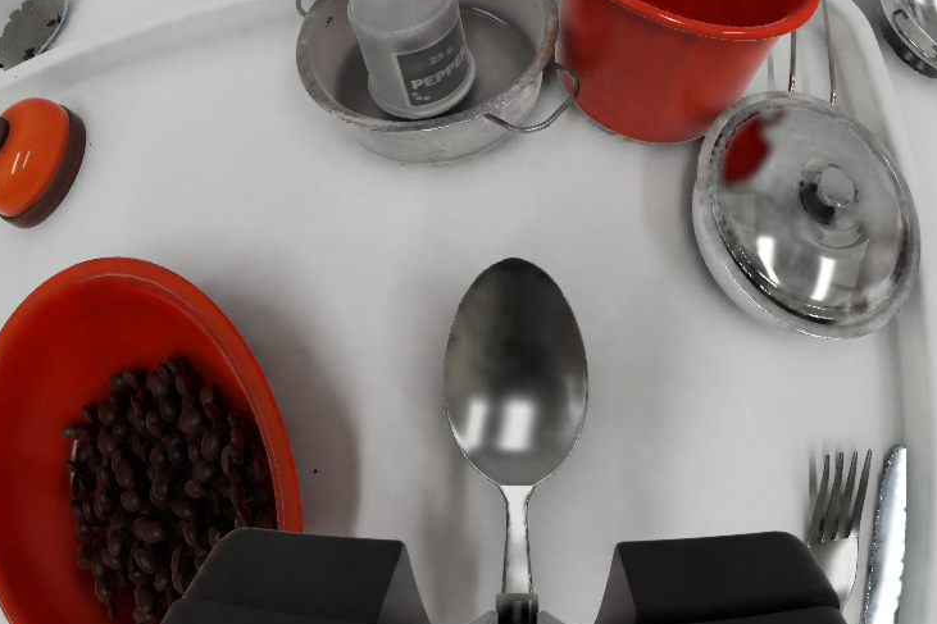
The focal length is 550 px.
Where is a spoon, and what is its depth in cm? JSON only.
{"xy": [497, 378], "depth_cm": 15.4}
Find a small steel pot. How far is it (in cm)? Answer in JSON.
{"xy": [500, 17], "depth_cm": 21.1}
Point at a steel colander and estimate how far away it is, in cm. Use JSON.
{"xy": [935, 27], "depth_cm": 21.9}
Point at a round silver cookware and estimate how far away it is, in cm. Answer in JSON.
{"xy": [790, 318], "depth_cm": 17.1}
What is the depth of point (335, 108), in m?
0.17
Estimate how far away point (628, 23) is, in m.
0.14
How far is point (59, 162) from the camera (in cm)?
19.3
